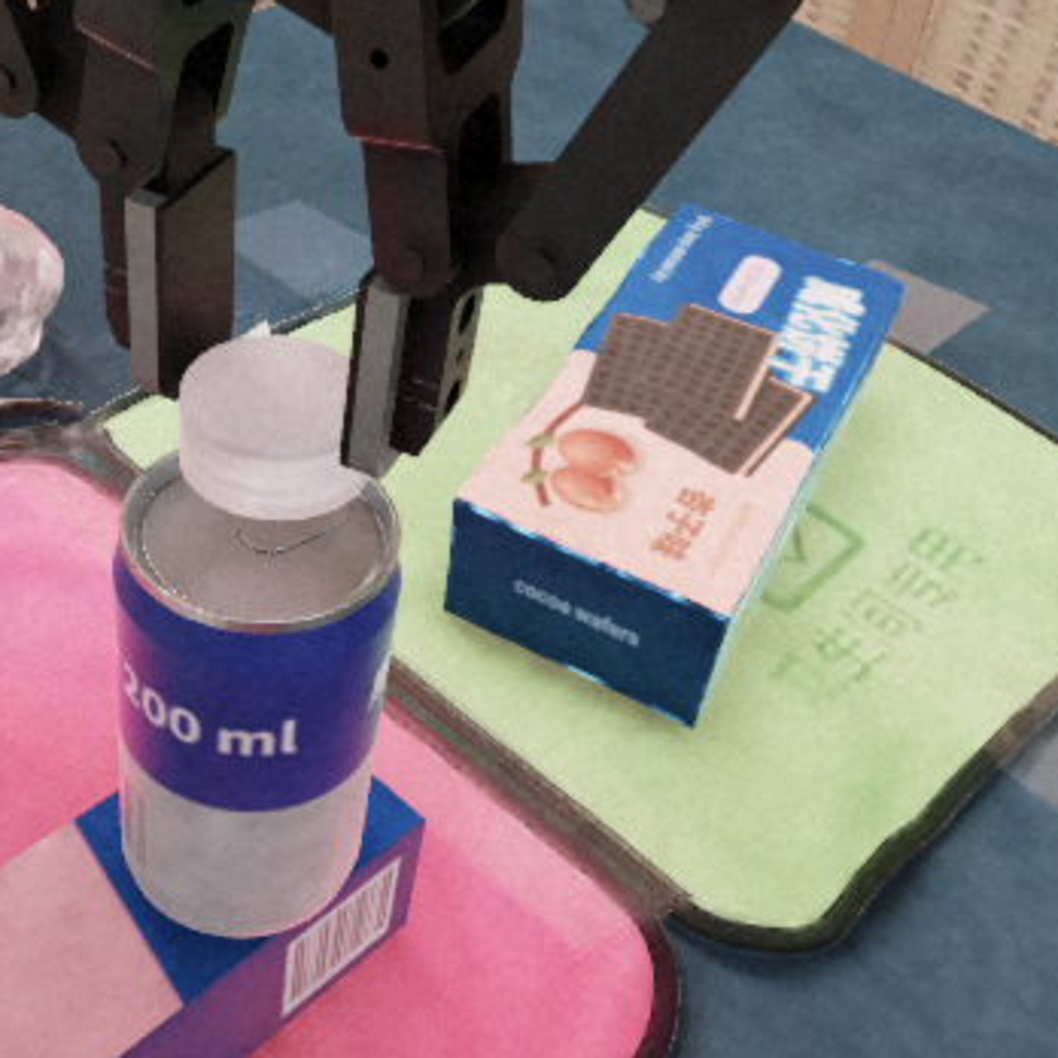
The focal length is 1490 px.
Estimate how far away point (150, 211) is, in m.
0.22
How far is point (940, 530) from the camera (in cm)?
54.2
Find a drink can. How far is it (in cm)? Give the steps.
Pixel: (278, 788)
Edges: (115, 679), (379, 719)
Size in the image = √((379 − 115)² + (719 − 679)²) = 267 px
True size ≈ 5.2 cm
Distance from the camera = focal length × true size / size in the image = 1490 × 5.2 / 267 = 29.0 cm
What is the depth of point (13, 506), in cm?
48.3
